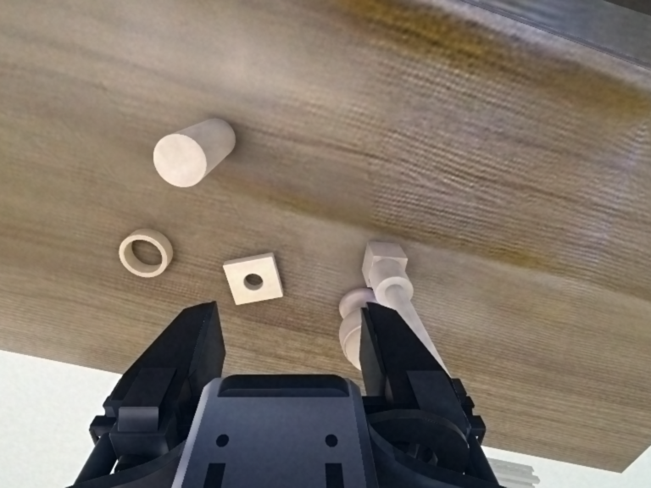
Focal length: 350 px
(1) What depth would a depth sensor at the camera report for the square block at (273, 280) in m?
Solution: 0.312 metres
(2) If I'm looking through this camera, how far away is point (603, 236) in m?
Solution: 0.325 metres
(3) Can you estimate how far the thick cylinder at (191, 152) is from the square block at (273, 280) in m?
Solution: 0.155 metres
(4) Range to the thick cylinder at (191, 152) in m?
Solution: 0.183 metres
(5) For this image, determine the depth of the cube block at (395, 252). Give it in m.
Solution: 0.295 metres
(6) The small cylinder at (379, 279) is less than 0.1 metres from camera, true?
Solution: No
(7) How much farther from the camera is point (620, 417) than the ring at (138, 269) in m?
Solution: 0.132 metres
